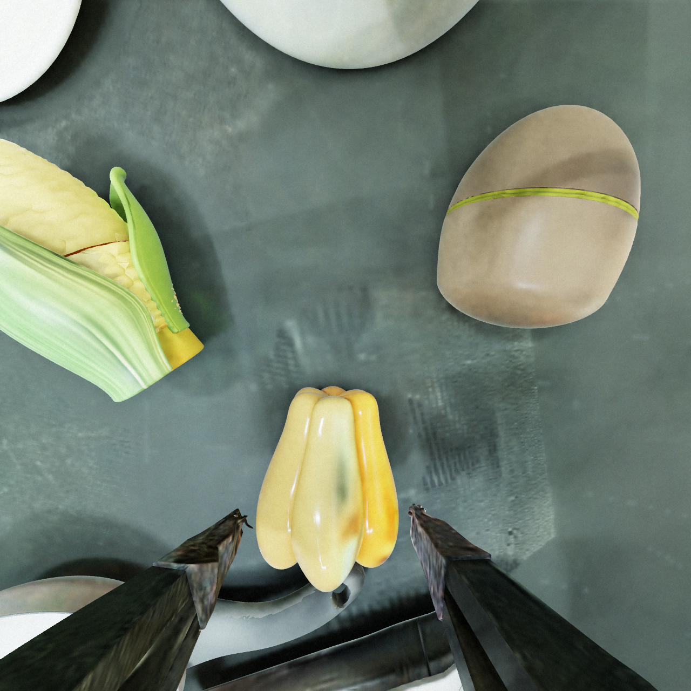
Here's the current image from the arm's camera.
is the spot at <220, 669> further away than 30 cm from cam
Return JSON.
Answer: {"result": false}
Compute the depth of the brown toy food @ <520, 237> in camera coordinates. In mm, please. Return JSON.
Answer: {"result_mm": 67}
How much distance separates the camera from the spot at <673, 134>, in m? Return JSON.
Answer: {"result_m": 0.099}
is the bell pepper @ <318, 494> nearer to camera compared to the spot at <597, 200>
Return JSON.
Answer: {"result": false}
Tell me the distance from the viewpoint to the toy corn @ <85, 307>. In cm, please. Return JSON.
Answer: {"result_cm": 7.3}
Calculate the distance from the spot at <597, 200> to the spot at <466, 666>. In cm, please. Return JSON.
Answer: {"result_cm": 11.5}
